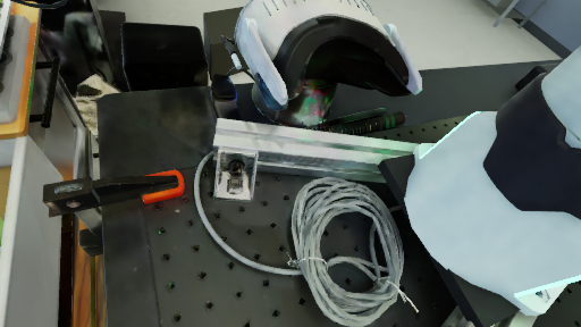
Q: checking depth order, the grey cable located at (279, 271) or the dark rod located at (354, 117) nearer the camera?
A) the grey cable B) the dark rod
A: A
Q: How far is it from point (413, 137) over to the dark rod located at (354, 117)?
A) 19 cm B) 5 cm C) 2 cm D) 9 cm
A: D
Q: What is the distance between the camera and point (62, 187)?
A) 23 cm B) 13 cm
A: A
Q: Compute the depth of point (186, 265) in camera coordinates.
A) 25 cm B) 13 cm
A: A
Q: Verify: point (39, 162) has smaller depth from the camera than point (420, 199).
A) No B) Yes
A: A
